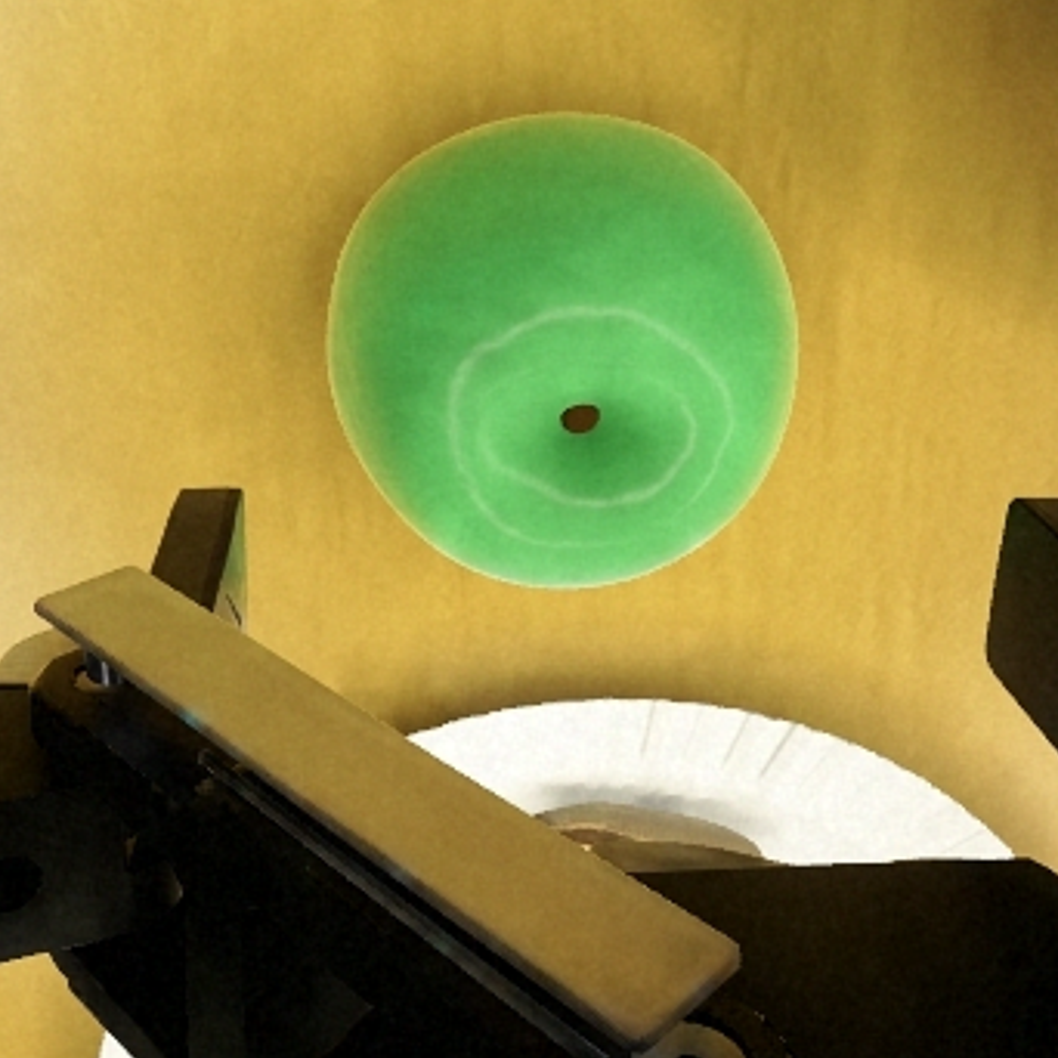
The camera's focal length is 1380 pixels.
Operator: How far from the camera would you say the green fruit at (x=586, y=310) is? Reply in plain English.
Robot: In this image, the depth of the green fruit at (x=586, y=310) is roughly 19.5 centimeters.
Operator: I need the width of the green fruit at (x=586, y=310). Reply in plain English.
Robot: To fit around the green fruit at (x=586, y=310), the fingers should spread 7.2 centimeters.
